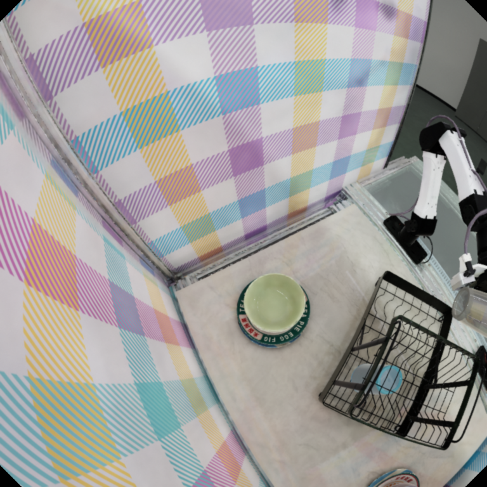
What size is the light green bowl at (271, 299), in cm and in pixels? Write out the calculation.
Actual size ≈ 15.6 cm
Opposite edges: (243, 302), (305, 302)
Size in pixels = 305 − 243 = 62 px
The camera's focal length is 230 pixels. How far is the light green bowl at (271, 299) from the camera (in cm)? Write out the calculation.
Depth = focal length × actual size ÷ size in pixels = 230 × 15.6 ÷ 62 = 57.9 cm
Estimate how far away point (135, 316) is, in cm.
36.8
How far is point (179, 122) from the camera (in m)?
0.372
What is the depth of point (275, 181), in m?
0.634
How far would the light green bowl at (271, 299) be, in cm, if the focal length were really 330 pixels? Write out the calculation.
Depth = focal length × actual size ÷ size in pixels = 330 × 15.6 ÷ 62 = 83.0 cm
